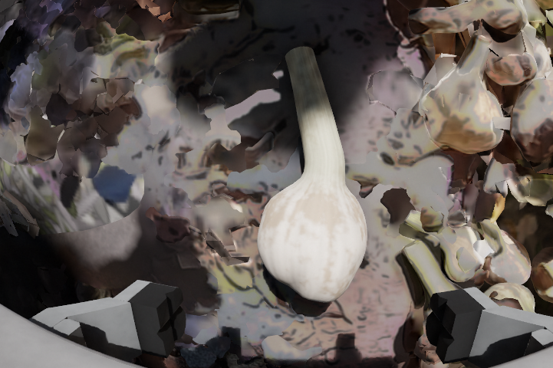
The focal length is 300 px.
1. How would you describe where pixel (148,90) is, relative to the fingers, on all three gripper axes in inches?
left by 4.8, up by 3.8 and forward by 4.7
2. From fingertips to pixel (107,15), what's the distance in inches? Number only.
10.3
